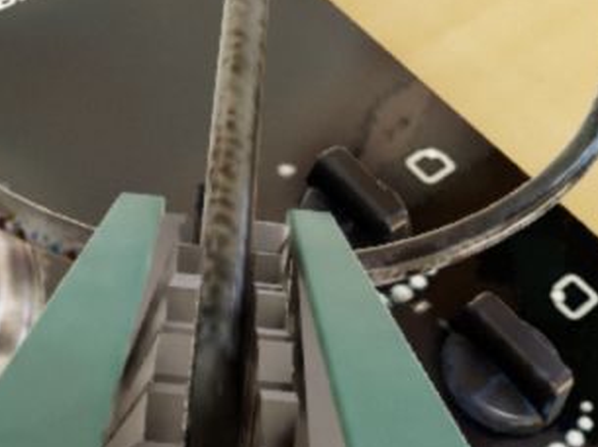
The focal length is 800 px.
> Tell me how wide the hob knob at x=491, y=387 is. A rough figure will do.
Maybe 4 cm.
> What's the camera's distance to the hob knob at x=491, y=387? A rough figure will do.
I'd say 20 cm.
